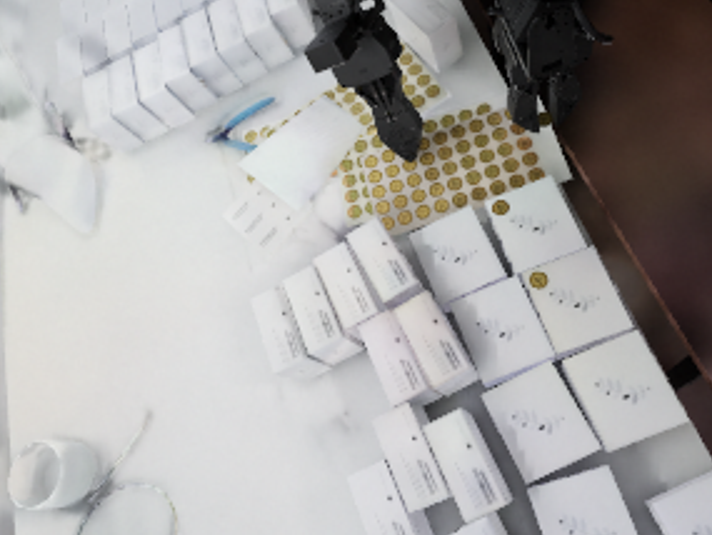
<question>In this picture, how far from the camera is pixel (418, 353)?</question>
<answer>about 0.678 m</answer>
<question>In this picture, how far from the camera is pixel (450, 278)?</question>
<answer>about 0.733 m</answer>
<question>In this picture, how far from the camera is pixel (78, 83)?</question>
<answer>about 0.999 m</answer>
<question>In this picture, how far from the camera is pixel (296, 113)?</question>
<answer>about 0.931 m</answer>
